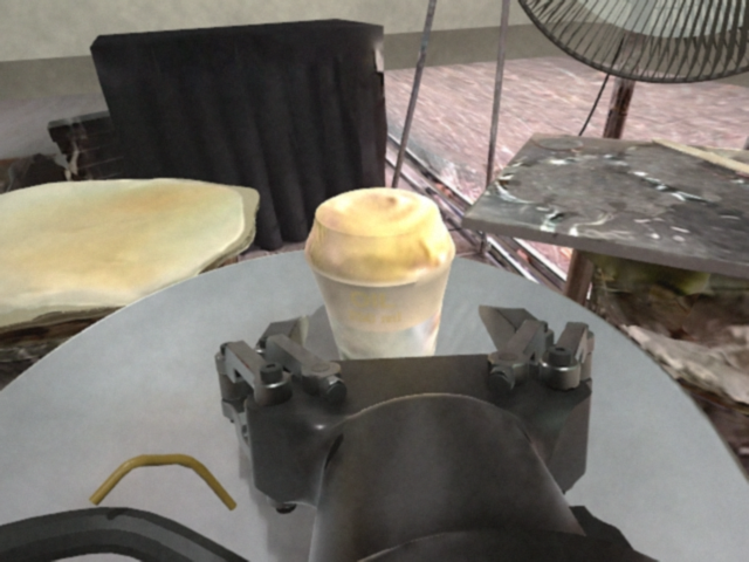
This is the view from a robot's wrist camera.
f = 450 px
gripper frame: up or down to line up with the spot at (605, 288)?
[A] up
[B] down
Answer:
B
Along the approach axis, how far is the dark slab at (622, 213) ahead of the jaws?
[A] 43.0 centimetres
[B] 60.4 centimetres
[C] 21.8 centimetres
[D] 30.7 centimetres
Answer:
C
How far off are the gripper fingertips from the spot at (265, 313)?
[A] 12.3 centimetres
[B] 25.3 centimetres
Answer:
A
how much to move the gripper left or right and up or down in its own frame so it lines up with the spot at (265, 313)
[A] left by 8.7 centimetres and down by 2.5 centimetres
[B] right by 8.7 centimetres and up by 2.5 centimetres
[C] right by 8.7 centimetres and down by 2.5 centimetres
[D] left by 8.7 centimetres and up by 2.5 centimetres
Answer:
A
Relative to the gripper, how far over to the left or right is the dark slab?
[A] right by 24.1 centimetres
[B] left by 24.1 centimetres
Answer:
A
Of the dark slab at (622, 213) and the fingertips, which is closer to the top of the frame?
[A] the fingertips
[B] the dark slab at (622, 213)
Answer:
B
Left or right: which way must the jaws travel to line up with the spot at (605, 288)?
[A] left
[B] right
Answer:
B
